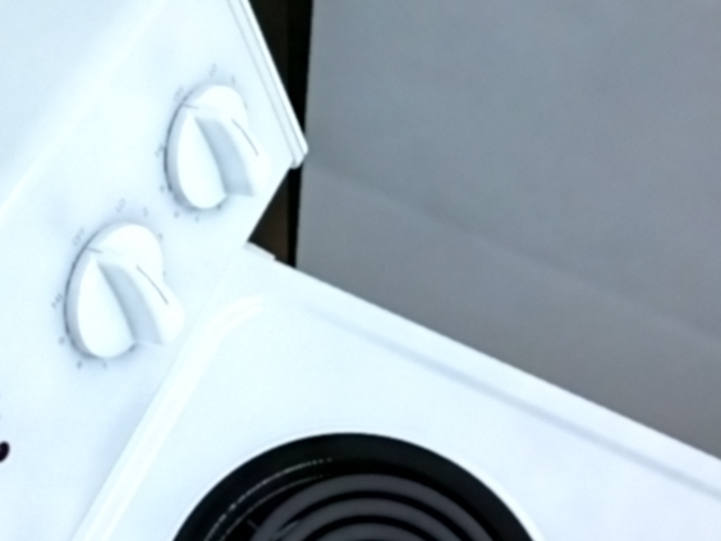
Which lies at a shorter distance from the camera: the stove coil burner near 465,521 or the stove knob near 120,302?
the stove knob
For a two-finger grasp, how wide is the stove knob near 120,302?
34mm
